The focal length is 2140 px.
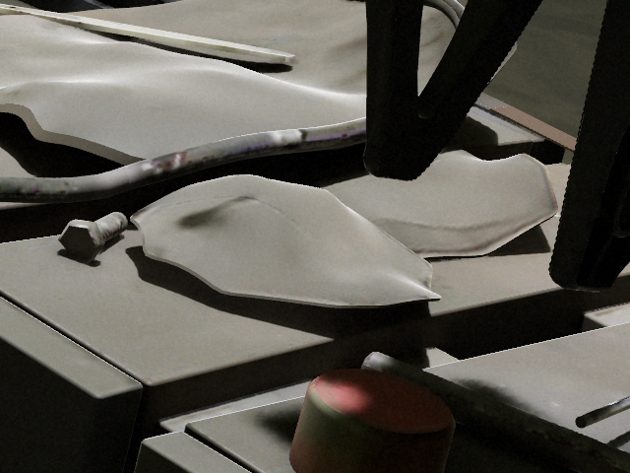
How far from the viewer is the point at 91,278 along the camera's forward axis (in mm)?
484

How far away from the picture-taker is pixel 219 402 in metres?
0.460

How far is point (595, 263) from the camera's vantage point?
0.400m

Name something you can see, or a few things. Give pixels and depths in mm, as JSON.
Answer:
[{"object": "flat grey-beige sheet", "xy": [237, 240], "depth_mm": 495}, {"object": "steel bolt", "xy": [83, 239], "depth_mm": 490}]

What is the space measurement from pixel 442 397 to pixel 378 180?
12.2 centimetres

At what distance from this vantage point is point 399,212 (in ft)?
1.841

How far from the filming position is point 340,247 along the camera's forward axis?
511 millimetres

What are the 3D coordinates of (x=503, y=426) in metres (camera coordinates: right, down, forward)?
(0.040, 0.040, 0.458)

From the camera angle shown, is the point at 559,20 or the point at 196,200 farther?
the point at 559,20

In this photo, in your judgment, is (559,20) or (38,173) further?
(559,20)

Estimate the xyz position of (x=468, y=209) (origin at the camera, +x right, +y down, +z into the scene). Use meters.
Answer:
(0.041, -0.007, 0.575)

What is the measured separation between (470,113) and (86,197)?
0.682 feet

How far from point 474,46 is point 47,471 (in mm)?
123

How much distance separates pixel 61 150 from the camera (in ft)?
1.822

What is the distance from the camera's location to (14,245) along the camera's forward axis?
49.1 cm

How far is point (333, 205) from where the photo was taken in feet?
1.704

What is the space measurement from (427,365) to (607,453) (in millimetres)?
69
